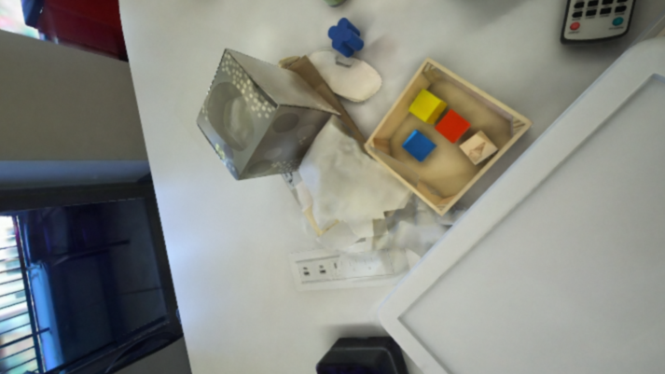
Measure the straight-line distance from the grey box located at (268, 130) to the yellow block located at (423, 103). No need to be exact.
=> About 20 centimetres.
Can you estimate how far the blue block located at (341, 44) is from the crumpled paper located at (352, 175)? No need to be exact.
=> About 19 centimetres.
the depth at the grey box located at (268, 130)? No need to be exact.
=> About 30 centimetres.
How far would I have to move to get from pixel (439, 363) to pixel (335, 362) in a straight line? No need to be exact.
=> About 19 centimetres.
